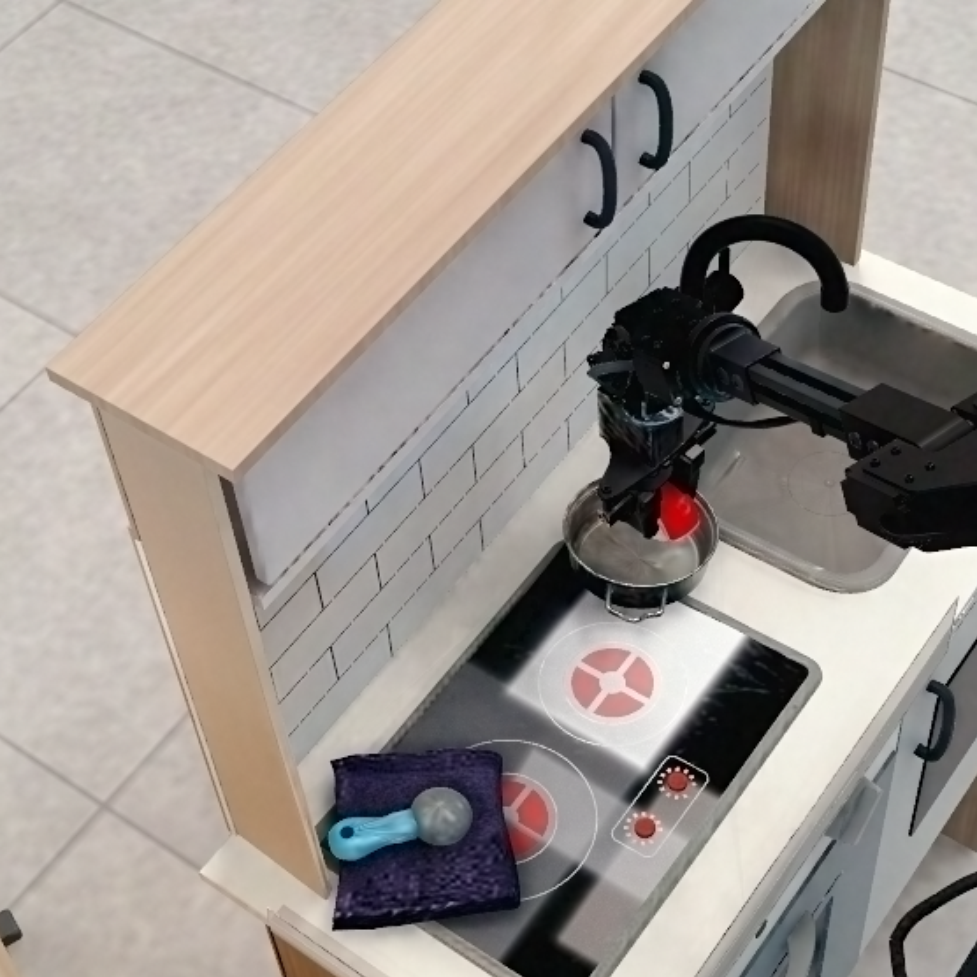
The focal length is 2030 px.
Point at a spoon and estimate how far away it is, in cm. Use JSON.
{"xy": [454, 812], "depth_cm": 117.4}
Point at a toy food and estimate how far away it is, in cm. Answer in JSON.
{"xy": [677, 506], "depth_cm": 125.8}
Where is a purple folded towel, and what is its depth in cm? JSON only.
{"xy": [375, 900], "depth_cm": 115.8}
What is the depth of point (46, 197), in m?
2.563
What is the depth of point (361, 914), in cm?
115.4
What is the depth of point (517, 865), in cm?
118.0
